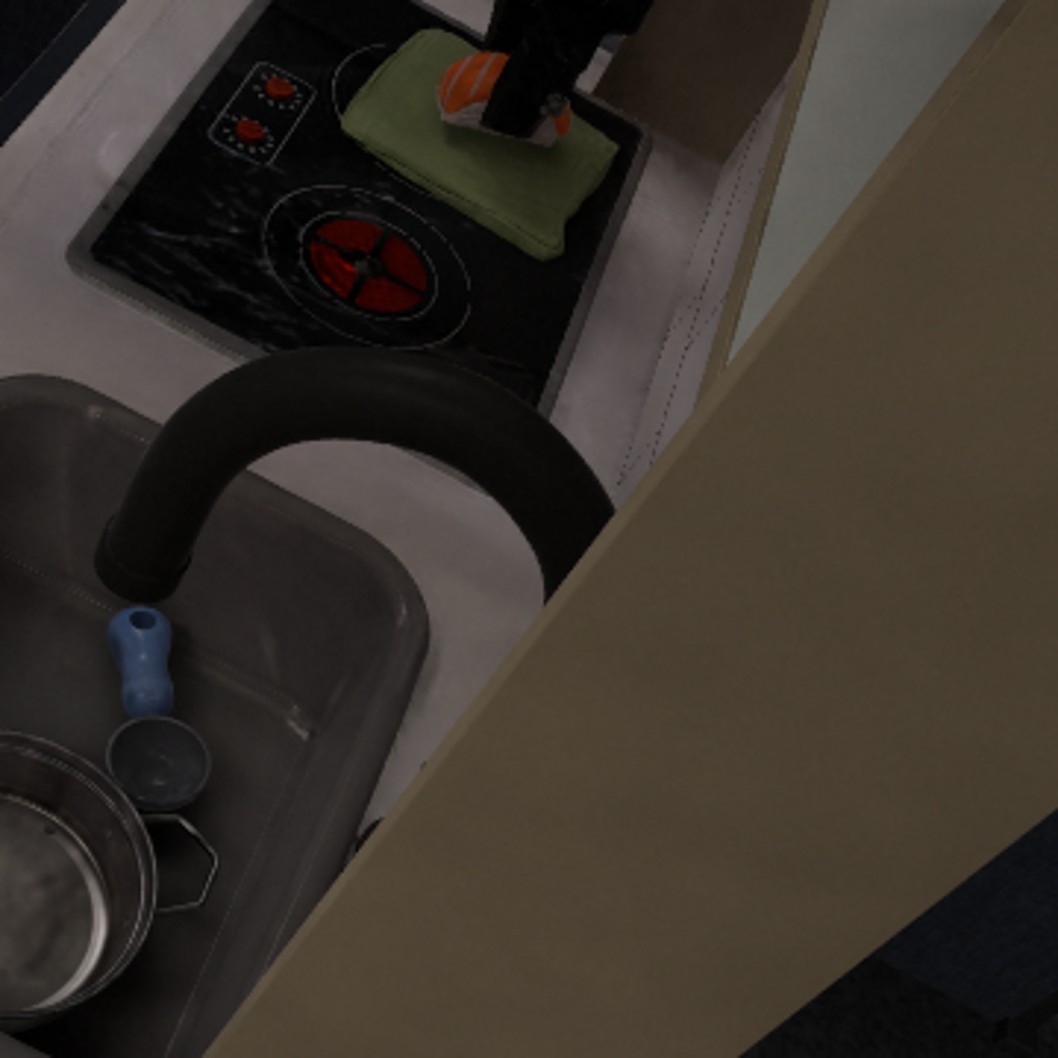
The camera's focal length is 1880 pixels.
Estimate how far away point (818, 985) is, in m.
0.329
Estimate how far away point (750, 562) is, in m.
0.268
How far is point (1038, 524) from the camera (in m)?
0.248
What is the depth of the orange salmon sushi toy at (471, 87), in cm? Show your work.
True span ≈ 3.2 cm
Edges: (468, 125), (474, 53)
Apparent span = √((474 − 468)² + (125 − 53)²) = 72 px
Depth = focal length × true span ÷ apparent span = 1880 × 3.2 ÷ 72 = 83.6 cm
